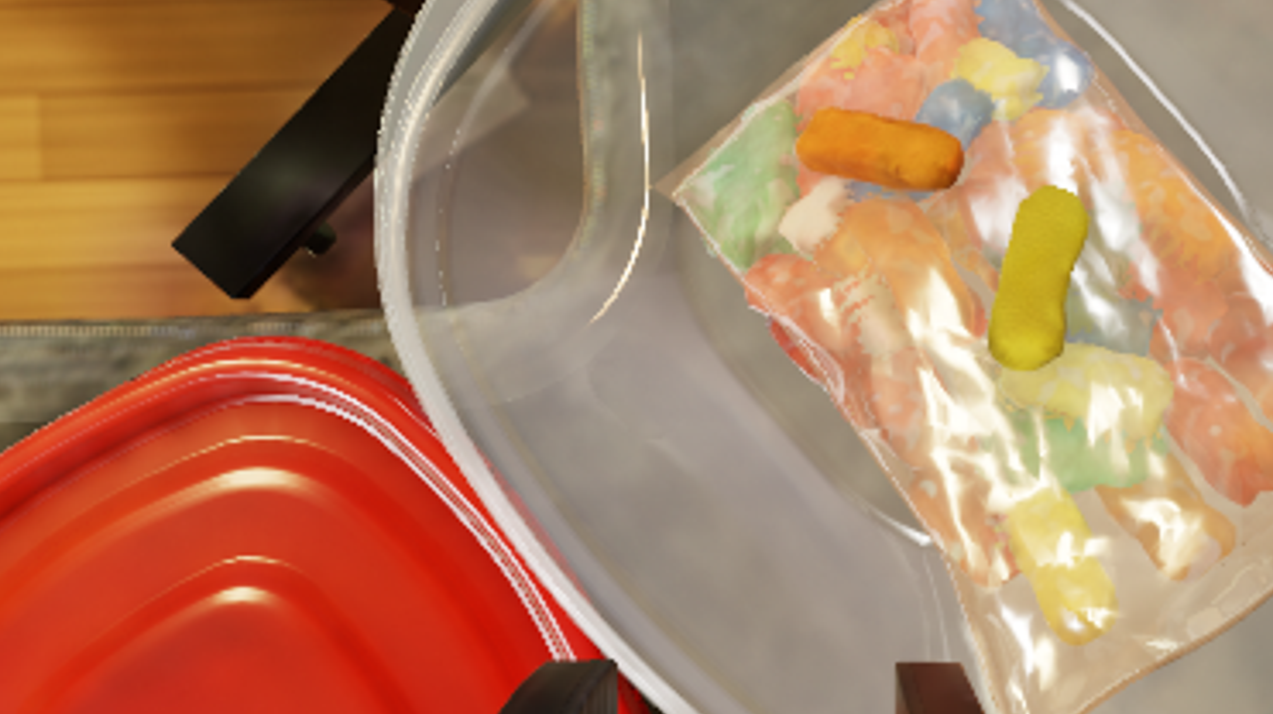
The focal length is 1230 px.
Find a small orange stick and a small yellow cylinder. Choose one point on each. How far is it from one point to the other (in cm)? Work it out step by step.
Small orange stick: at (828, 145), depth ≈ 21.1 cm
Small yellow cylinder: at (1020, 296), depth ≈ 19.6 cm
Offset across the image ≈ 4.0 cm
Depth offset = 21.1 − 19.6 = 1.5 cm
Distance = √(offset across the image² + depth offset²) = √(4.0² + 1.5²) = 4.3 cm
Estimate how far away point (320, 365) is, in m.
0.241
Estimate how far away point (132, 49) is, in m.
1.164
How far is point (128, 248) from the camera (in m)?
1.169
